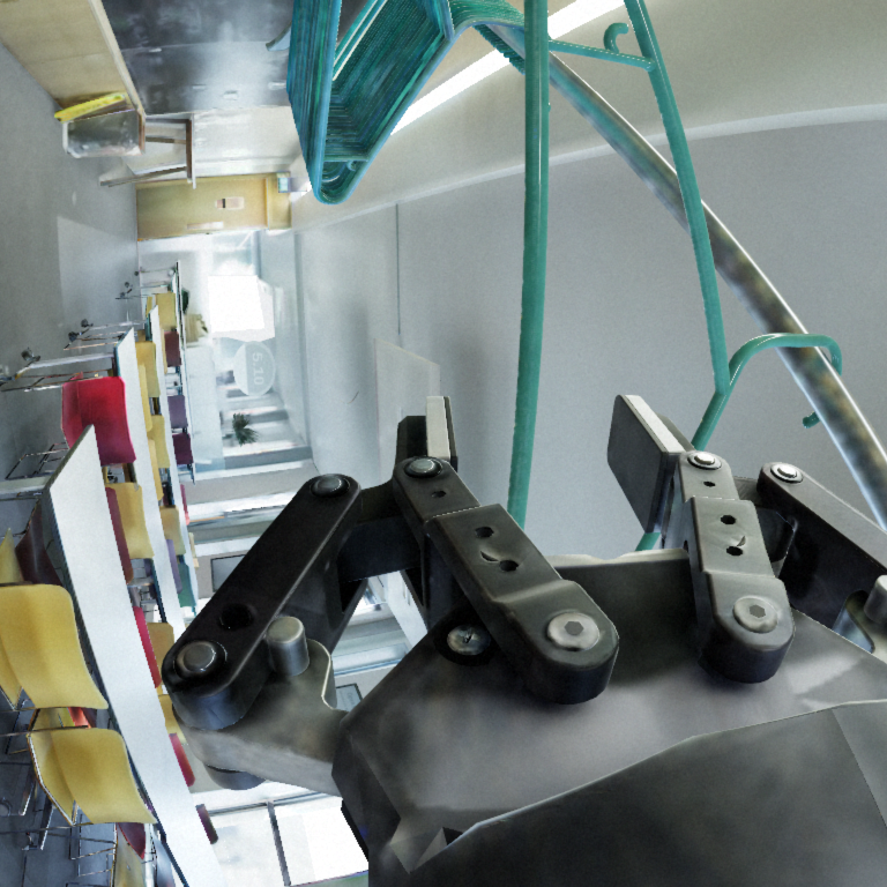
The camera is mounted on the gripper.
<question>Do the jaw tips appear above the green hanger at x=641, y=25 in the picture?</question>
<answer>no</answer>
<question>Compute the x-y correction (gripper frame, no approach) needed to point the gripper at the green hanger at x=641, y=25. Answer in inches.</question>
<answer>right: 2.3 inches and up: 5.1 inches</answer>
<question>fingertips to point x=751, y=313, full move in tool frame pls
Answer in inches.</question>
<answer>right: 7.2 inches, down: 0.5 inches and forward: 7.4 inches</answer>
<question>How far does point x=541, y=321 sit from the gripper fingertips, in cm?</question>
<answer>7.0 centimeters</answer>
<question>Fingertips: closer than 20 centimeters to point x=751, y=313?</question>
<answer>no</answer>
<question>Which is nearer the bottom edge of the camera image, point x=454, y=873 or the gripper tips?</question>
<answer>point x=454, y=873</answer>
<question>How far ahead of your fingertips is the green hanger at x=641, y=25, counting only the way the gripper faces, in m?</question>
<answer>0.090 meters</answer>
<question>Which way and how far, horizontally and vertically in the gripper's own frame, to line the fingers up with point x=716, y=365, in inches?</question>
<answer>right: 4.5 inches and down: 0.7 inches</answer>
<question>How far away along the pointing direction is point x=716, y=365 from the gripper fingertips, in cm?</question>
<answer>10.4 centimeters</answer>
